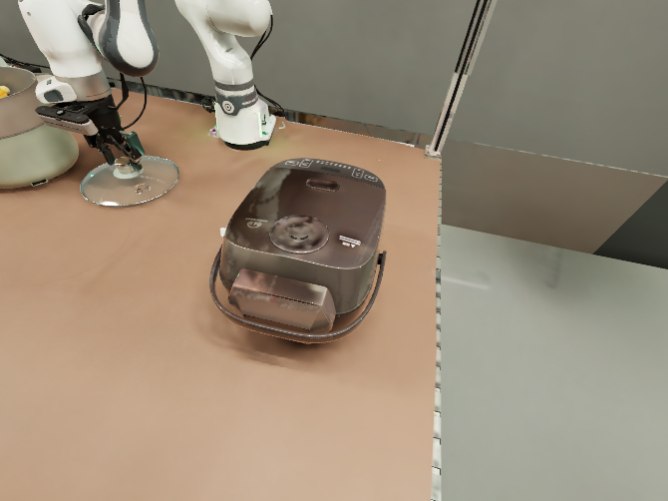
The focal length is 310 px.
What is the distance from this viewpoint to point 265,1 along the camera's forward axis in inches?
29.79

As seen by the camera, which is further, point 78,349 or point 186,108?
point 186,108

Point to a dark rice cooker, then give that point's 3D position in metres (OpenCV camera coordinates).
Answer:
[311, 234], at (-0.033, -0.024, 0.468)

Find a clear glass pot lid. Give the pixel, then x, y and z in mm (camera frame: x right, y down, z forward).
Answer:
(124, 189), at (-528, -154, 796)

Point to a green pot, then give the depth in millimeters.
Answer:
[37,163], 782 millimeters

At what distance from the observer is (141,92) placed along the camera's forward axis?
1.82 metres

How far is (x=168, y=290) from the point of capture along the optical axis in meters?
0.63

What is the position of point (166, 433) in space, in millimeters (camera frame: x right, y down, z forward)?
(-248, 271, 455)

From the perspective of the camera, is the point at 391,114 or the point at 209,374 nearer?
the point at 209,374

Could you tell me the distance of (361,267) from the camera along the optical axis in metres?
0.44

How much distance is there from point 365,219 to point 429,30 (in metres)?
1.24

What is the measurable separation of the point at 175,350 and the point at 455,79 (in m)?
0.99

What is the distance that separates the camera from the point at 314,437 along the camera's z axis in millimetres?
463

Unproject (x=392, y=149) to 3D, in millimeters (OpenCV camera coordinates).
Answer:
(204, -351, 1084)

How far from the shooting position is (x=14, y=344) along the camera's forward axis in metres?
0.53

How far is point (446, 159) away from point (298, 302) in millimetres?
1531

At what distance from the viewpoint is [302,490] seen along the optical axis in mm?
418

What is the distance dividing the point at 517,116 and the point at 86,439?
6.023 feet

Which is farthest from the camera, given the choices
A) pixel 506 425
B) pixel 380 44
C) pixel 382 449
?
pixel 380 44

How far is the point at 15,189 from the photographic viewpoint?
2.653 ft
